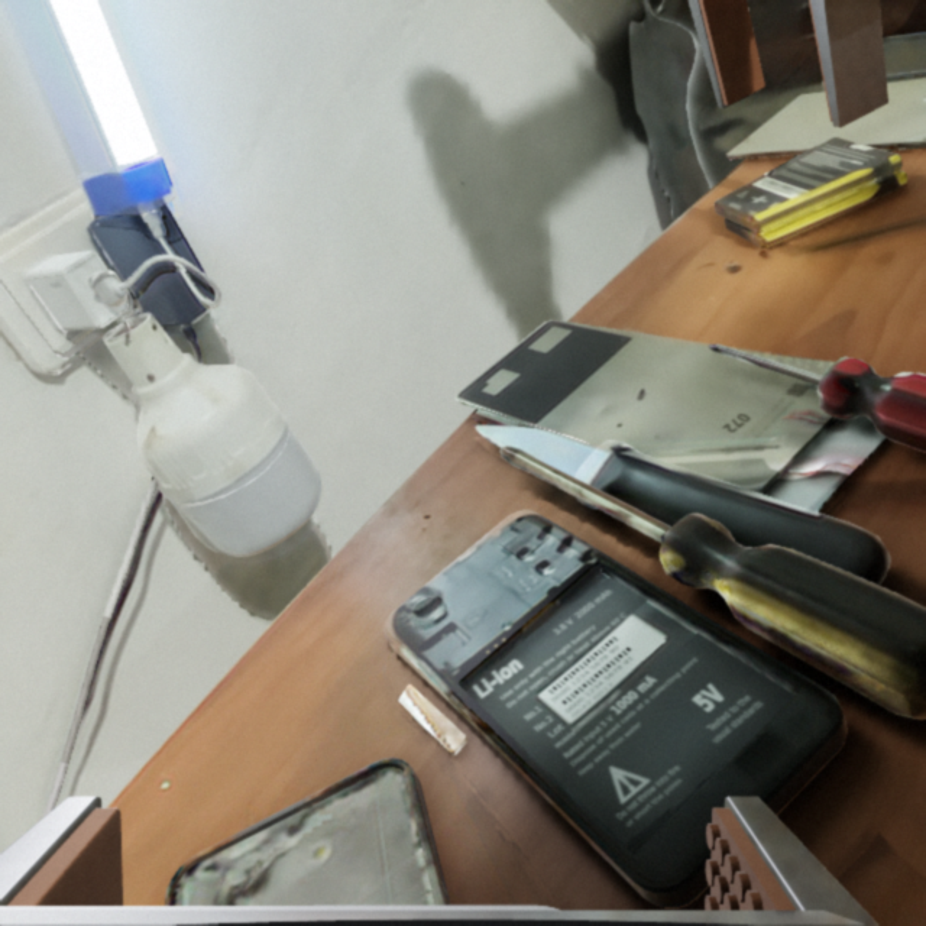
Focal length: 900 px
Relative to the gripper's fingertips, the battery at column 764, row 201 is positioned 138 mm to the right, 150 mm up and 270 mm forward.
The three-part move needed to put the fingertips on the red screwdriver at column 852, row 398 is 118 mm to the right, 64 mm up and 131 mm forward.
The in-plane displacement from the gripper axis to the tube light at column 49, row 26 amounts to 172 mm to the left and 225 mm up.
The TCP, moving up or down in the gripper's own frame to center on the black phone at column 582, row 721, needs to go 15 mm down.
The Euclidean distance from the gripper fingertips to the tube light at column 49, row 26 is 392 mm.
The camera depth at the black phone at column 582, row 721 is 217 mm.
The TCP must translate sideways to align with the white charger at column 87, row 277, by 166 mm to the left.
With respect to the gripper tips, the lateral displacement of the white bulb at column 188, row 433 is 121 mm to the left.
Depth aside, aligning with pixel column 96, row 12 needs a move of 152 mm to the left and 231 mm up.
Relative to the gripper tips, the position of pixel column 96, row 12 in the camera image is higher.
